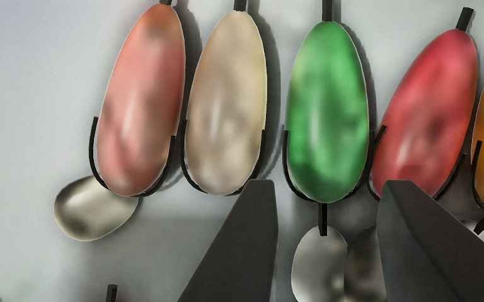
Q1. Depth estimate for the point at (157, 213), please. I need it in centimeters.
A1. Approx. 11.5 cm

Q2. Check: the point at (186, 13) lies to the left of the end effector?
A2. Yep

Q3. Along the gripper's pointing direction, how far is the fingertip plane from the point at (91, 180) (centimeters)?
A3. Approx. 1.6 cm

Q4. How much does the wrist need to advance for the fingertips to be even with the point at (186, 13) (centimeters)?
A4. Approx. 3.2 cm

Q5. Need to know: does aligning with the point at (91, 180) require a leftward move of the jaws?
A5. Yep

